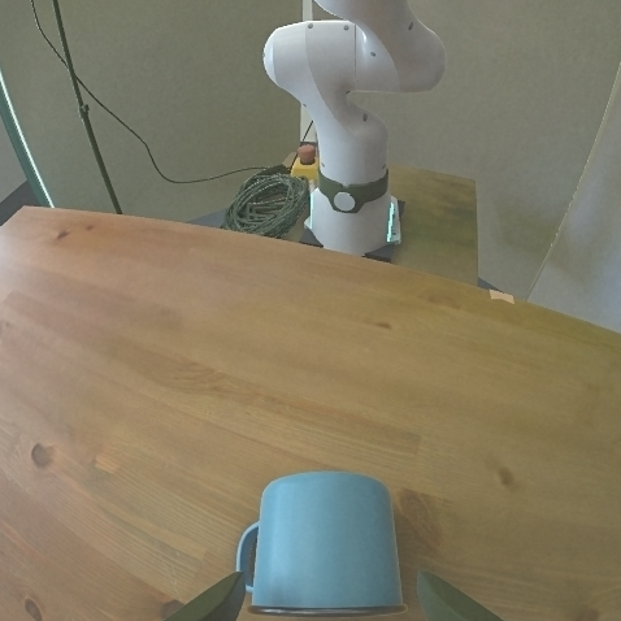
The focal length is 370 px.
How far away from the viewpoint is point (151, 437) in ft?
0.92

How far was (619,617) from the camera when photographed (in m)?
0.14

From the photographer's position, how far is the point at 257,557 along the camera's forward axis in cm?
16.8

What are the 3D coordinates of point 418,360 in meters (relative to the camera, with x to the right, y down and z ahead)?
(0.097, 0.044, 0.321)

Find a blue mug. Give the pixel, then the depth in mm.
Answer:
(343, 557), 148 mm

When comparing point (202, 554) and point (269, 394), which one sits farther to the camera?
point (269, 394)

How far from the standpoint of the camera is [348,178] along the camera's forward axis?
547 millimetres

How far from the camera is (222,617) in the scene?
0.11m

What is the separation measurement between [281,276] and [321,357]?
0.379 feet

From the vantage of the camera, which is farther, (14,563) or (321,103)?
(321,103)

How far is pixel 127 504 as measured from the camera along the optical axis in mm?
240

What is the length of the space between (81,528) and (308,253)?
0.36 meters

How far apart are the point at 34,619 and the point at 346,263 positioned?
0.47m

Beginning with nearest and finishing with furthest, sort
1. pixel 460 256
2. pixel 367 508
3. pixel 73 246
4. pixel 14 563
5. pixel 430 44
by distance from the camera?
pixel 367 508, pixel 14 563, pixel 430 44, pixel 73 246, pixel 460 256

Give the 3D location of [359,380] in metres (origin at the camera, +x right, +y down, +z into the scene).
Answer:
(0.042, 0.059, 0.311)

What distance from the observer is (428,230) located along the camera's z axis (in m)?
0.70

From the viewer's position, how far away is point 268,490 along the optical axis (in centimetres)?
19.2

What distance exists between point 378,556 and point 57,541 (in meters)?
0.26
